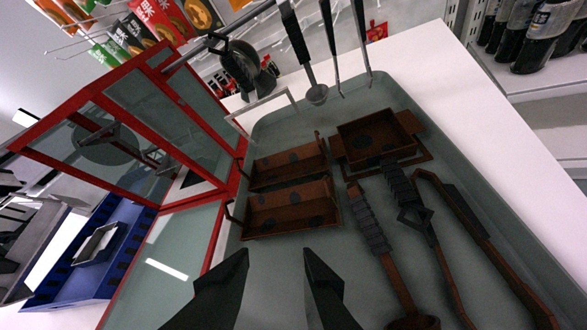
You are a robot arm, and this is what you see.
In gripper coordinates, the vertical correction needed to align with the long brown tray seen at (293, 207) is 1 in down.
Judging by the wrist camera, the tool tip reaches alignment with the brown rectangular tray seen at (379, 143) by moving up.
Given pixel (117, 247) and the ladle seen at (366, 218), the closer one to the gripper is the ladle seen at (366, 218).
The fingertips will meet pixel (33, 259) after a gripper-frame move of 11 in left, 3 in down and 4 in forward.
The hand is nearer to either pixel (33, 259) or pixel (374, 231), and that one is pixel (374, 231).
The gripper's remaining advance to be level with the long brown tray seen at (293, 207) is 4 in.
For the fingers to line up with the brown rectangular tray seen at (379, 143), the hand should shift 5 in right.
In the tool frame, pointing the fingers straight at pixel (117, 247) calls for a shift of 13 in left and 6 in down.
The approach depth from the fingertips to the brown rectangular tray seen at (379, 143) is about 6 in.
